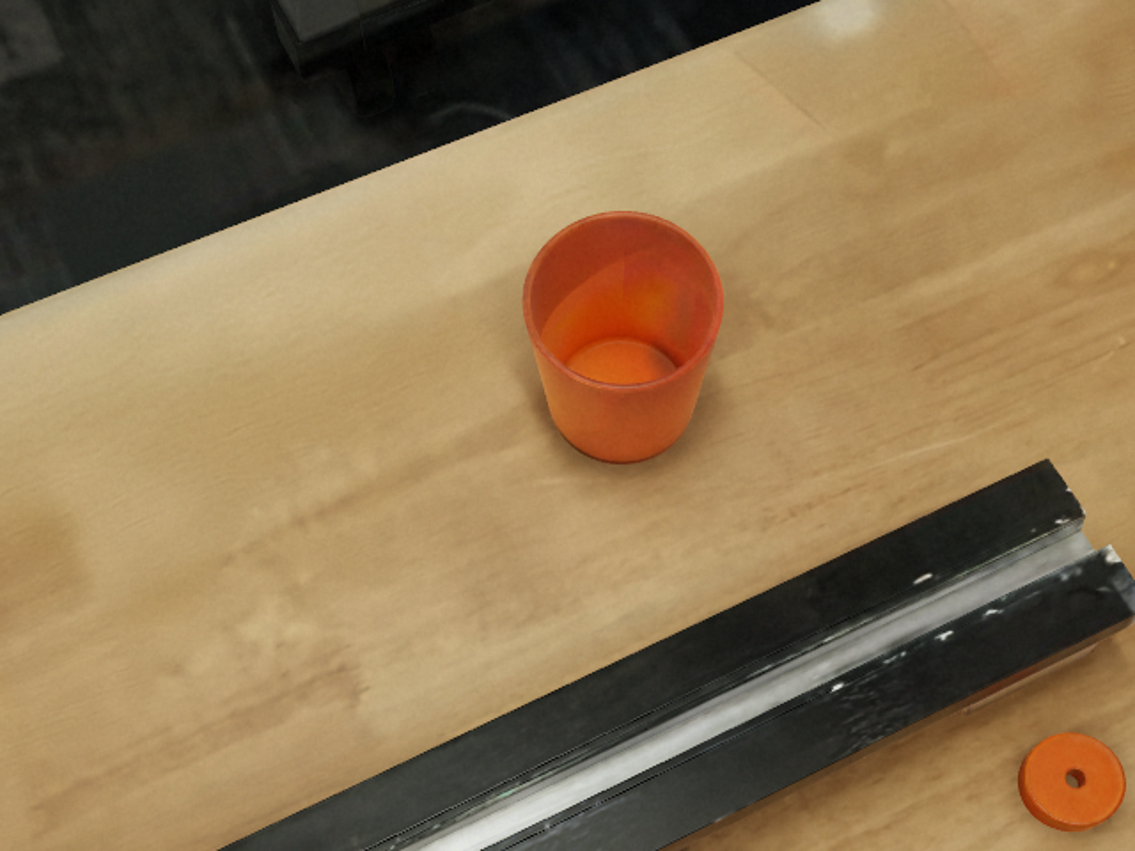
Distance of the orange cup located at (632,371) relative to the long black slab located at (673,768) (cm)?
19.8 cm
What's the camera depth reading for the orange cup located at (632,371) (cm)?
86.9 cm
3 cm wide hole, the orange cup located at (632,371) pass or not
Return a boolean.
False
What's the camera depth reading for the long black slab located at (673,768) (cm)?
73.1 cm
